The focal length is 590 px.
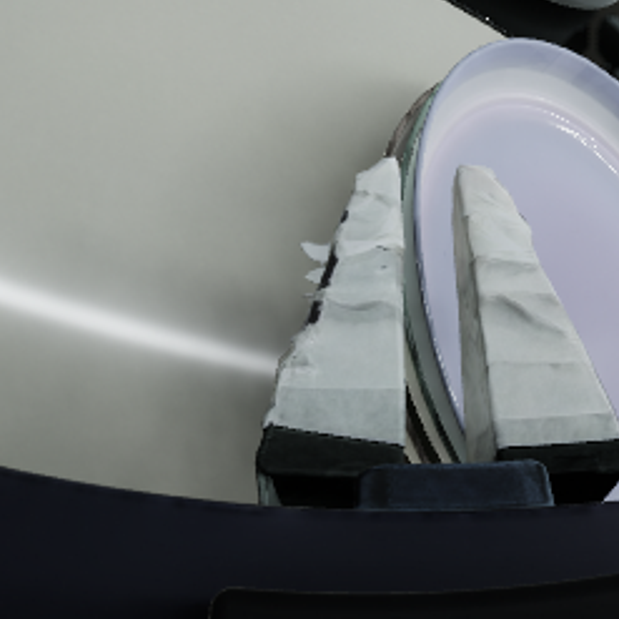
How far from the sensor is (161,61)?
16.4cm

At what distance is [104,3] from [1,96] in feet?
0.157

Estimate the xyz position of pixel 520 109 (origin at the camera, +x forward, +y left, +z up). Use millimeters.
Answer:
(201, -79, 75)

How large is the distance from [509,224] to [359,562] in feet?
0.228

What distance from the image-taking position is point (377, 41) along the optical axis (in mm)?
211

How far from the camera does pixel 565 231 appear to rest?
194mm

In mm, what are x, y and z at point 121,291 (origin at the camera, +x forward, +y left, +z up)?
(142, 47, 4)

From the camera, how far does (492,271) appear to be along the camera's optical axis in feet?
0.292

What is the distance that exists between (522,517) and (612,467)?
0.020 meters

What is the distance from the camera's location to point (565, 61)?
195 mm

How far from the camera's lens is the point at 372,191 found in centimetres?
10.9

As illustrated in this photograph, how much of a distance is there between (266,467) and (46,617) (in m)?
0.031

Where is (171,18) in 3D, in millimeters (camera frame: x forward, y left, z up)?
(169, 46, 92)

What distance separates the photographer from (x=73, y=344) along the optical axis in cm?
13.3

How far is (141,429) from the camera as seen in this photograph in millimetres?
136

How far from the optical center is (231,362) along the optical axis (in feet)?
0.496

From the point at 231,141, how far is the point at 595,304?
13.6cm
